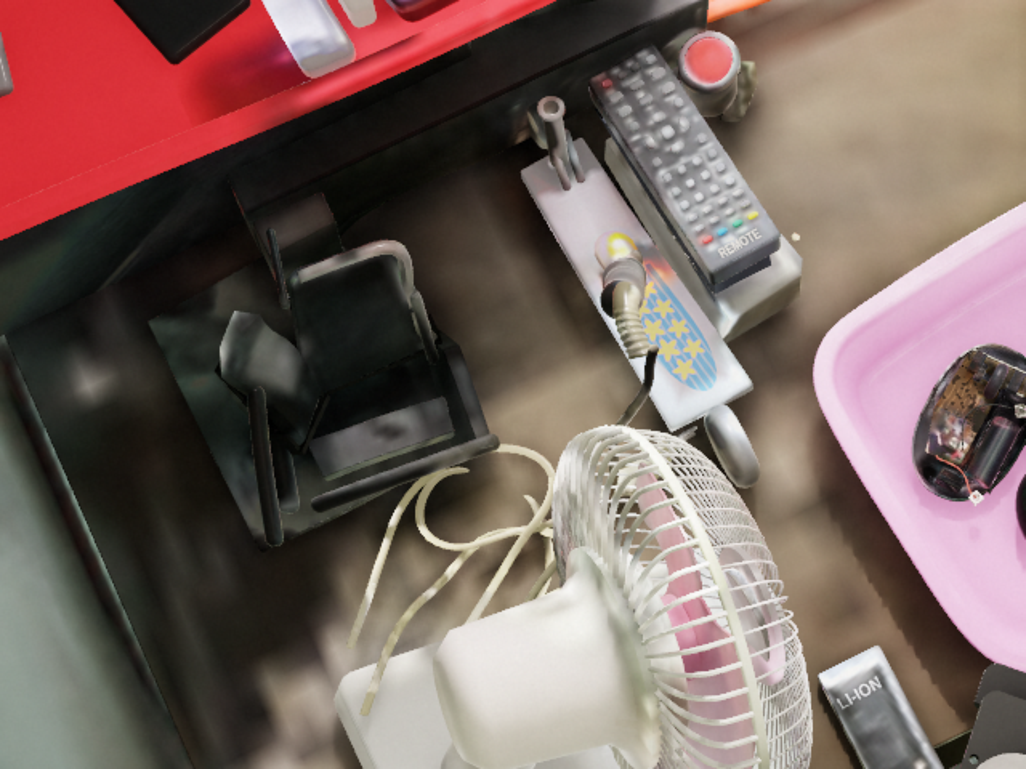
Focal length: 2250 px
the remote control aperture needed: 1.8 inches
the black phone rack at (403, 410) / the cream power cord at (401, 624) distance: 4.5 inches
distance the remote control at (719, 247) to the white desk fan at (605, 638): 11.0 inches
